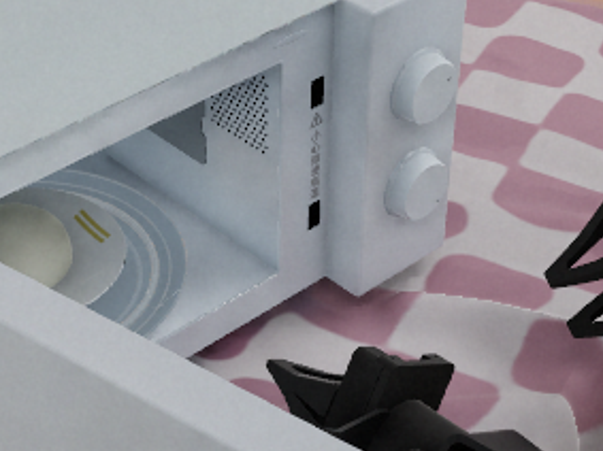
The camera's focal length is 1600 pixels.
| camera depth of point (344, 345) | 115.9 cm. |
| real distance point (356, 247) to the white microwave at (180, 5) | 22.7 cm. |
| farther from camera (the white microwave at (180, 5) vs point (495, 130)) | Point (495, 130). |
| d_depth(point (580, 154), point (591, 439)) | 18.7 cm. |
